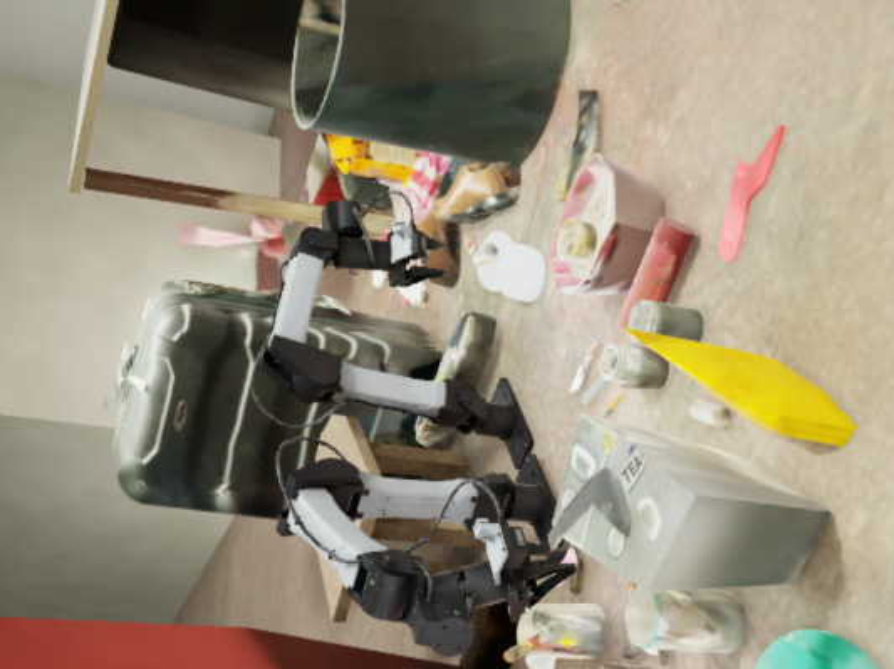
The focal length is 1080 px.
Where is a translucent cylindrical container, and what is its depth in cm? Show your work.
Location: (675, 621)
Opposite edges: (626, 617), (746, 623)
Span in pixels = sqrt((746 - 626)^2 + (623 - 617)^2) = 120 px
Physical span: about 14.6 cm
Depth = focal length * physical span / span in pixels = 1080 * 14.6 / 120 = 131.4 cm
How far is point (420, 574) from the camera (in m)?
1.399
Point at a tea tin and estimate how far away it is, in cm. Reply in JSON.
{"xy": [710, 525], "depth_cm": 113.7}
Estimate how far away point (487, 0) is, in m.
2.011
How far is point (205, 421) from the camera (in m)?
2.098
